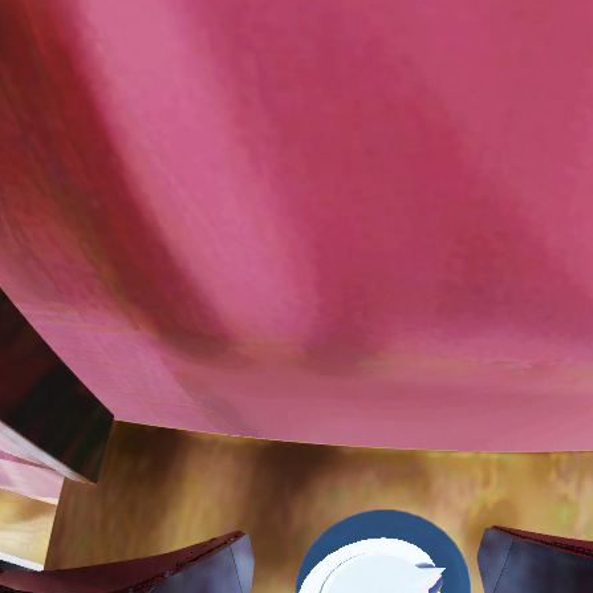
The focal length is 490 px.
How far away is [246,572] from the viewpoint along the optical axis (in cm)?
9.4

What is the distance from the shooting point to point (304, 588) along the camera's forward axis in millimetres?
94

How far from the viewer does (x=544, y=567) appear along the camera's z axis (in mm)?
65

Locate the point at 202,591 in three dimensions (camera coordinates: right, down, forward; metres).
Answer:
(-0.015, 0.045, 0.066)

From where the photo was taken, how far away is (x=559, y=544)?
63 mm

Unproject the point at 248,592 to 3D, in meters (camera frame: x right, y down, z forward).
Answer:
(-0.012, 0.065, 0.095)

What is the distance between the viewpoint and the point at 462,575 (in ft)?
0.35

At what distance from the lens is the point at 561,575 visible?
5.9 cm

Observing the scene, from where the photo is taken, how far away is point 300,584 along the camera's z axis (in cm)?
10.9

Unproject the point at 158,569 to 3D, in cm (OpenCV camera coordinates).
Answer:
(-1.9, 3.5, 5.6)

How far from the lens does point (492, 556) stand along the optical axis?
0.291 ft

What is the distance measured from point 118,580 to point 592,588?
0.06 m

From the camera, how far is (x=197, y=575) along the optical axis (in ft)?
0.21

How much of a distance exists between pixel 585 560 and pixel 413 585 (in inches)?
1.26
